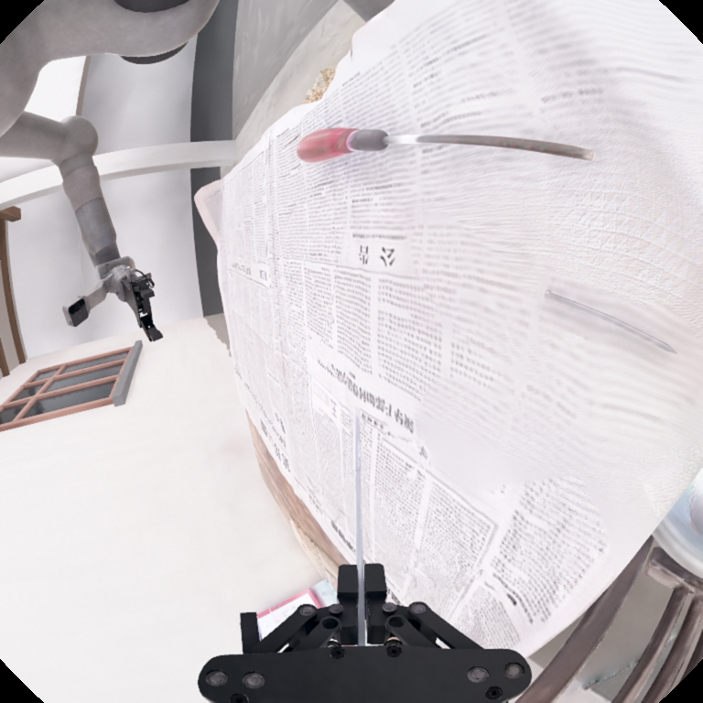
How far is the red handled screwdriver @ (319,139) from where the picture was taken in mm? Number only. 171
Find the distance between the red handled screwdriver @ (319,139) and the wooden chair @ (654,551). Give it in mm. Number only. 508
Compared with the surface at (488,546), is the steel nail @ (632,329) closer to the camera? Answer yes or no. Yes.
